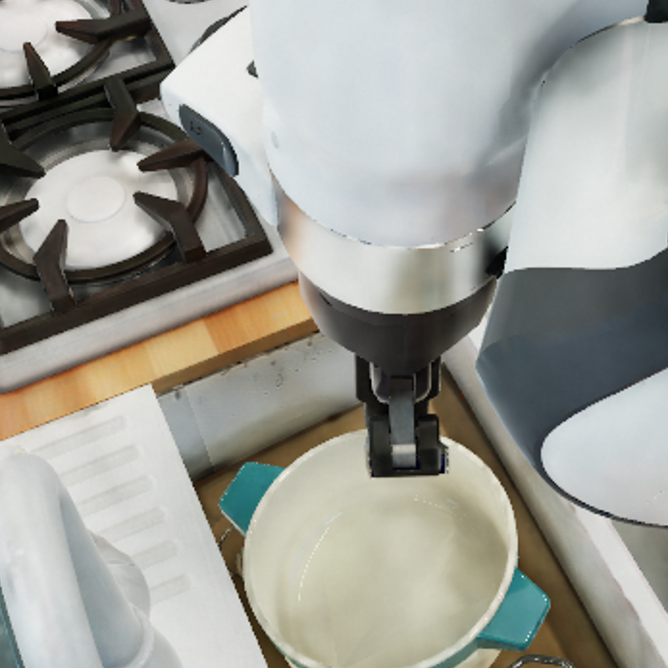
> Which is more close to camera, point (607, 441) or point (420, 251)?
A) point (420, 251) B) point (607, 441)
B
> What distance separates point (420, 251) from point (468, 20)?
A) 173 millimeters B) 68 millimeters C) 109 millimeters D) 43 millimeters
C
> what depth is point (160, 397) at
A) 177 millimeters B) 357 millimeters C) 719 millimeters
C
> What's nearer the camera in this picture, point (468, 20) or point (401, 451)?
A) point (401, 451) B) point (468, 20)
B
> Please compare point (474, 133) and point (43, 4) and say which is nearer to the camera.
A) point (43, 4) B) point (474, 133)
B
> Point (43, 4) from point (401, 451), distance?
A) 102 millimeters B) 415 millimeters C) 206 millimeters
B
